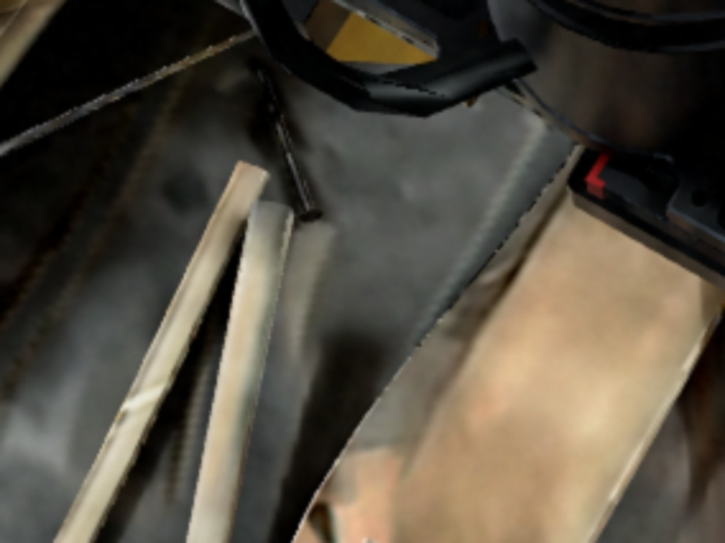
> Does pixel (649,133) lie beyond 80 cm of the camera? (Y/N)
N
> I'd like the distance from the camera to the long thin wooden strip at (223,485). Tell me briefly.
In camera coordinates, the long thin wooden strip at (223,485) has a depth of 70.1 cm.
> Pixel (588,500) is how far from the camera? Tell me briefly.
In this image, the depth of pixel (588,500) is roughly 71.3 cm.
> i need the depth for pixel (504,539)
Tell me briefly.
The depth of pixel (504,539) is 70.6 cm.
